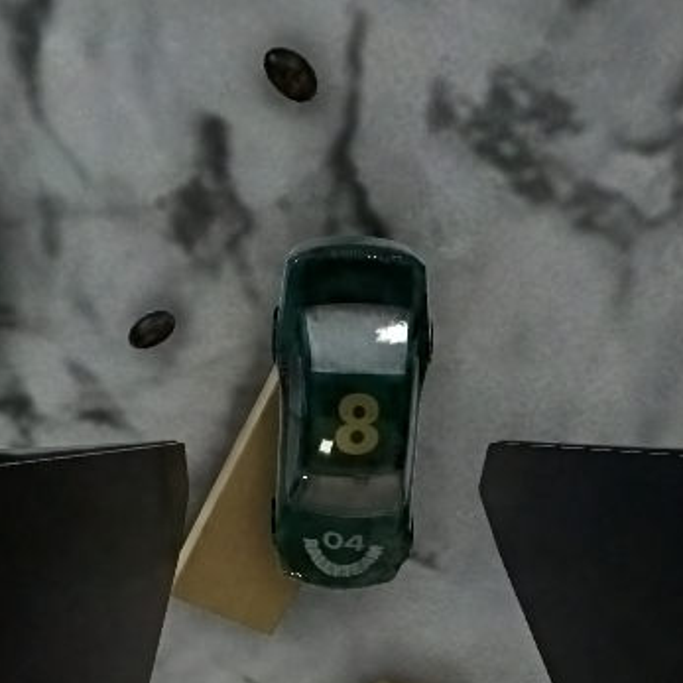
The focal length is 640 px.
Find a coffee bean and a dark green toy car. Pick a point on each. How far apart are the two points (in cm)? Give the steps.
Coffee bean: at (290, 83), depth: about 11.7 cm
Dark green toy car: at (355, 302), depth: about 10.6 cm
Difference in the image plane: about 4.2 cm
Depth difference = 11.7 - 10.6 = 1.1 cm
Straight-line distance = sqrt(difference in the image plane^2 + depth difference^2) = sqrt(4.2^2 + 1.1^2) = 4.3 cm
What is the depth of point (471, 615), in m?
0.159
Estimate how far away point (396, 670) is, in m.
0.165
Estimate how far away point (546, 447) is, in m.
0.084
